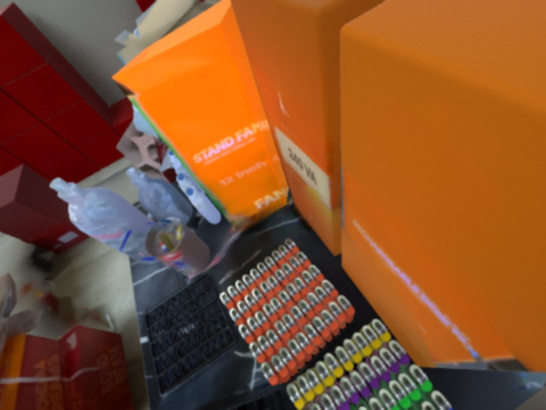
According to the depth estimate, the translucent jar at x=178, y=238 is 37.3 centimetres from the camera.
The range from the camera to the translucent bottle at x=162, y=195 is 41.9 centimetres.
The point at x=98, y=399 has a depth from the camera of 88.9 centimetres.
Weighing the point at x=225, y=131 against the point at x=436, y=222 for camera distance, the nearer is the point at x=436, y=222.
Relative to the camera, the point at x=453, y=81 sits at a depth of 7.2 centimetres.
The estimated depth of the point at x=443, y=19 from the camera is 8.5 centimetres.
